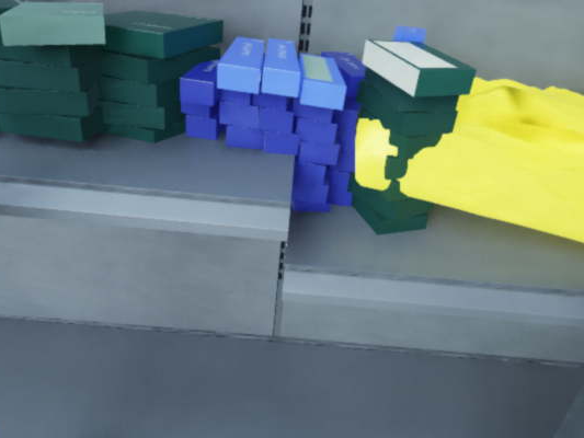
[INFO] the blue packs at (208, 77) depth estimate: 61.9 cm.
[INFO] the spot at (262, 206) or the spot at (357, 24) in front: The spot at (262, 206).
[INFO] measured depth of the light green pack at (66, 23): 53.4 cm.
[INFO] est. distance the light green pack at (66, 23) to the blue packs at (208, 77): 15.4 cm.
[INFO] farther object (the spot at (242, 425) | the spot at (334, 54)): The spot at (242, 425).
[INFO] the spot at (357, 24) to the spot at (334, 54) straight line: 9.4 cm.
